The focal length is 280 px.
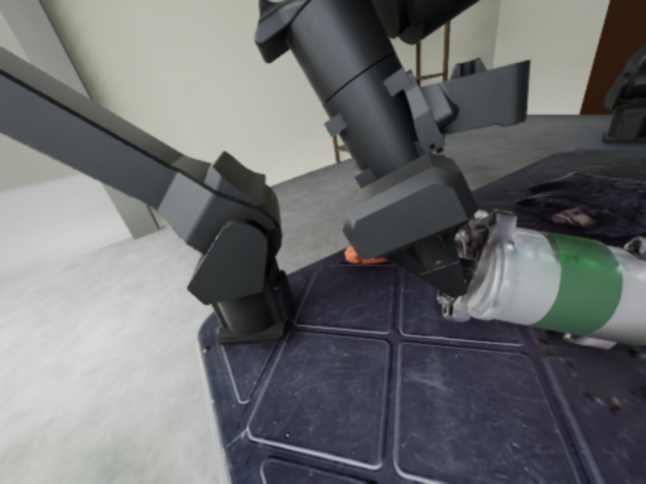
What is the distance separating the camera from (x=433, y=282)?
18.5cm

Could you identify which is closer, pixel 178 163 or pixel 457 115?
pixel 457 115

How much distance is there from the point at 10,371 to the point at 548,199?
6.906 feet

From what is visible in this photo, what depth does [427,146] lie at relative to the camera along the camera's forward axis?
171 millimetres

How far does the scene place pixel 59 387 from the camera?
3.803 feet

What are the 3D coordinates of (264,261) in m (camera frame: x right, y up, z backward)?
(-0.043, -0.014, -0.205)

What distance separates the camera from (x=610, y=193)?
1.176ft

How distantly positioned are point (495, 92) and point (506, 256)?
0.093m

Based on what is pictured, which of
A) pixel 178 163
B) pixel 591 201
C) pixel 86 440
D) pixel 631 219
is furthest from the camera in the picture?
pixel 86 440

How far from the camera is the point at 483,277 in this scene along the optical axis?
0.181 meters

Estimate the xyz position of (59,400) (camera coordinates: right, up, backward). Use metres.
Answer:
(-1.048, -0.631, -1.104)

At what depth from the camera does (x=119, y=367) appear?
46.59 inches

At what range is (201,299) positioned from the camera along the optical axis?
211mm

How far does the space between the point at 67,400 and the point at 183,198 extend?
144.6 cm

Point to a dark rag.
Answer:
(612, 207)

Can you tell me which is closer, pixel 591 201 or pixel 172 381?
pixel 591 201

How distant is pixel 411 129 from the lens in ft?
0.573

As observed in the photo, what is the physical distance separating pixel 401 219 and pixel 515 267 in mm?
85
